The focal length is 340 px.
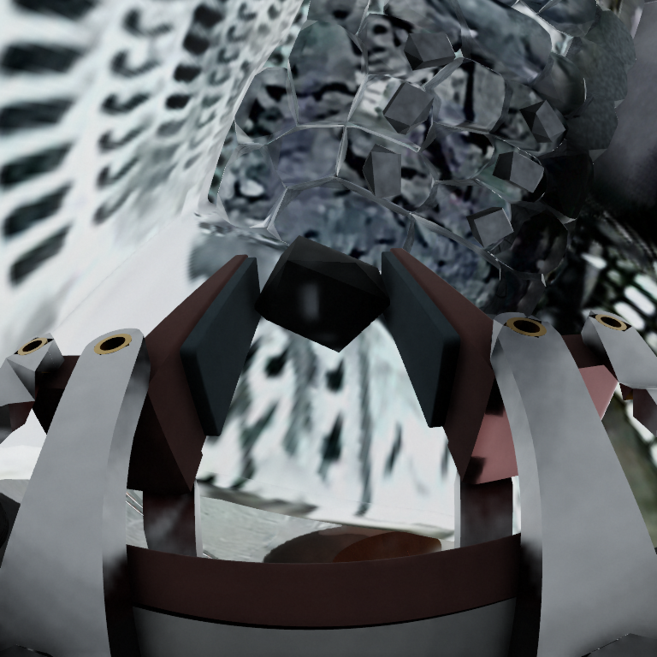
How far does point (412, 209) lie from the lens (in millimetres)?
256

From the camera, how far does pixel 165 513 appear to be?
0.149 ft

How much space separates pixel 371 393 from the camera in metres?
0.17

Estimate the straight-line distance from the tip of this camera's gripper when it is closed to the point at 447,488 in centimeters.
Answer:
10.6

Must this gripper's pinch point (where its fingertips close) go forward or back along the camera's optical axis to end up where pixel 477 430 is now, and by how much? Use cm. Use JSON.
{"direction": "back", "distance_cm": 6.4}

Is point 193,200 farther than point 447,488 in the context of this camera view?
Yes

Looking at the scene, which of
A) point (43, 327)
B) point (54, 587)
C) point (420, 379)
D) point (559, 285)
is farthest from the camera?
point (559, 285)

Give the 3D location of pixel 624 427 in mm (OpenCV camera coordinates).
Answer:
(204, 68, 164)

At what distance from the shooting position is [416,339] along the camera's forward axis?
6.8 cm

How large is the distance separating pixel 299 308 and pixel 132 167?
99 mm

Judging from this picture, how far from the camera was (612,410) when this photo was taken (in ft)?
0.59

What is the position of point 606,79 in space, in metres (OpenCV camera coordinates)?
(0.259, -0.232, 0.177)

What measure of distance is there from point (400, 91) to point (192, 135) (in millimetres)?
140

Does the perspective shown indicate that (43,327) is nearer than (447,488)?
Yes

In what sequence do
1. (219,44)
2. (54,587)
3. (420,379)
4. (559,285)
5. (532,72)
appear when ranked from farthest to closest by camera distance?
(559,285) > (532,72) > (219,44) > (420,379) > (54,587)

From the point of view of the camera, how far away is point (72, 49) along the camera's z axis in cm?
4.5

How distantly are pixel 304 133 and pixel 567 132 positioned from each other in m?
0.24

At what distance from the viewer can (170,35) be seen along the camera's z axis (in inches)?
3.22

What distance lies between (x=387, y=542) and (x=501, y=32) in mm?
663

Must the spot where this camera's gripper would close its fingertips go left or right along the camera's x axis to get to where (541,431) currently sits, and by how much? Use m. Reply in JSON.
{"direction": "right", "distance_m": 0.021}

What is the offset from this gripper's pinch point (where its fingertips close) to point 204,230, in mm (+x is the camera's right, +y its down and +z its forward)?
(-92, -60, 131)

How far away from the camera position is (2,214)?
2.07 inches

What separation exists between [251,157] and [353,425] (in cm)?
19.7

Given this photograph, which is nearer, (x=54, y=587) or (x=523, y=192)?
(x=54, y=587)

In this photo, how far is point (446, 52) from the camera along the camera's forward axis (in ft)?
0.57

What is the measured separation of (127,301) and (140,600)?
16.0 cm

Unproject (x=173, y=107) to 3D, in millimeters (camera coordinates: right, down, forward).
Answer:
(-71, -102, 122)
